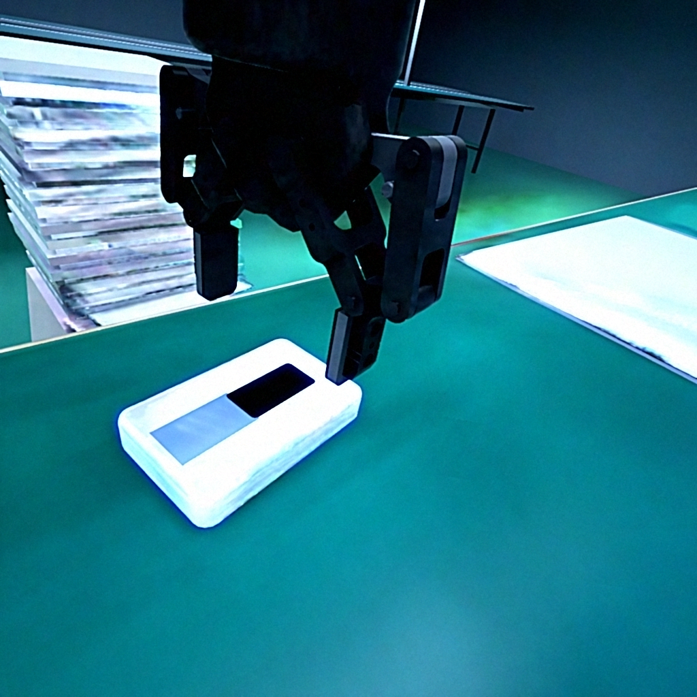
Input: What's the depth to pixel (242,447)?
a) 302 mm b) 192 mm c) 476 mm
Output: b
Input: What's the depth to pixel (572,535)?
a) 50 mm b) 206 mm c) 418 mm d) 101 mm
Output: b
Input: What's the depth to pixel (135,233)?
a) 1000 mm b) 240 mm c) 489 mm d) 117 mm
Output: a
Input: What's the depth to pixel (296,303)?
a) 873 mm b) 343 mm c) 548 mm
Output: b
